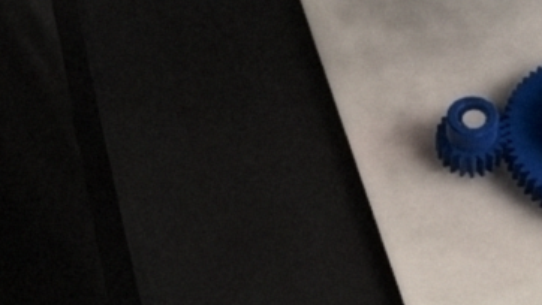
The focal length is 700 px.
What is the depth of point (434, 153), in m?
0.238
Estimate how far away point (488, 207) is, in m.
0.223
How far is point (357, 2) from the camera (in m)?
0.285
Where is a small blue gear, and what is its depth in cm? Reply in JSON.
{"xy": [476, 145], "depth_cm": 22.0}
